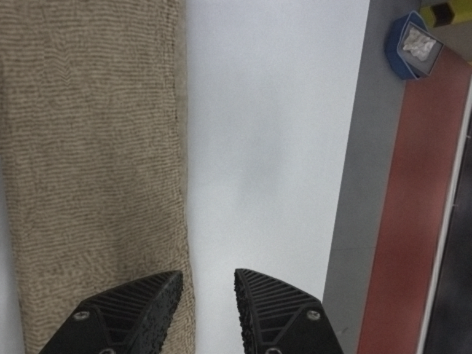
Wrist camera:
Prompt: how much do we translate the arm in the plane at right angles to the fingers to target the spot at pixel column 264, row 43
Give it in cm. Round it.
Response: Right: 3 centimeters, up: 13 centimeters.

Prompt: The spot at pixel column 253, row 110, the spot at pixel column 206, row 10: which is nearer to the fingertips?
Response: The spot at pixel column 253, row 110.

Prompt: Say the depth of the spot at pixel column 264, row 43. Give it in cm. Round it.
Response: Around 21 centimeters.

